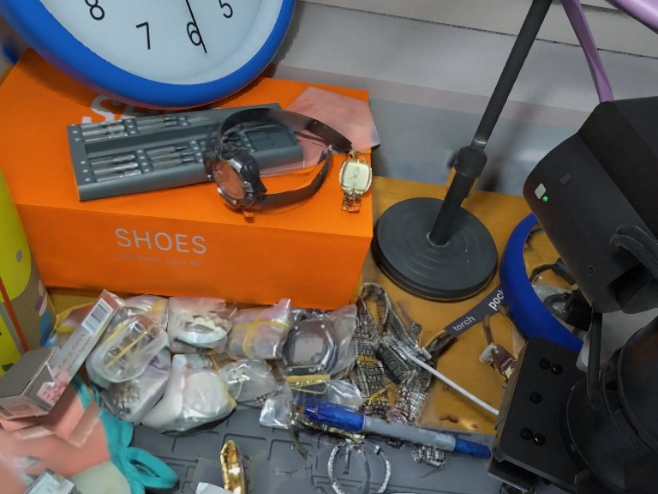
Operator: farther from camera: the spot at (425, 422) or the phone stand near (429, 241)? Return JSON.
Robot: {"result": "phone stand near (429, 241)"}
Operator: Work out how far the blue ring near (524, 308) is from the camera's viewpoint. [centimeters] Return JSON.
Robot: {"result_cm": 46.6}
Operator: Camera-to-spot at (333, 166) range? [centimeters] Return JSON.
Robot: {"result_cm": 43.7}
Operator: Along the viewing direction, how far away is the spot at (409, 298)? [centimeters] Return JSON.
Robot: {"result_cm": 50.0}
Operator: Which of the spot at (61, 224) and the spot at (339, 309) is at the front, depth-wise? Return JSON.
Robot: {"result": "spot at (61, 224)"}
Operator: What is the depth value of the spot at (275, 388)? [centimeters] Return JSON.
Robot: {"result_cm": 41.9}
